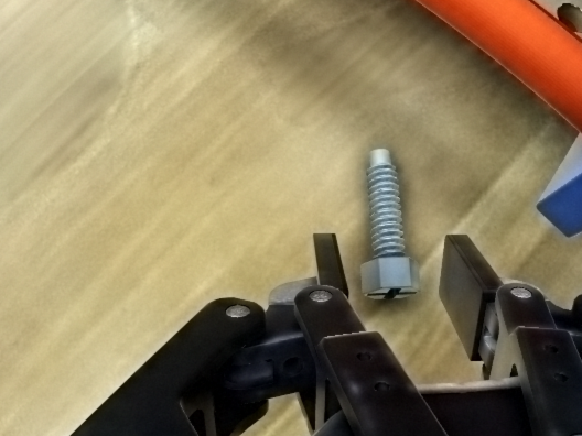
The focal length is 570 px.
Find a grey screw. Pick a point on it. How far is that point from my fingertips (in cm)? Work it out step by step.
Where the fingertips would meet: at (388, 263), depth ≈ 17.3 cm
Grey screw: at (388, 283), depth ≈ 17.7 cm
Forward = object depth − fingertip depth = 17.7 − 17.3 = 0.4 cm
Right of the fingertips ≈ 0.1 cm
Down from the fingertips ≈ 0.6 cm
Total distance = √(forward² + right² + down²) = √(0.4² + 0.1² + 0.6²) = 0.7 cm
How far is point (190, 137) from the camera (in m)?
0.204
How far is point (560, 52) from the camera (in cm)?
13.5
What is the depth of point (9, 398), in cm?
18.8
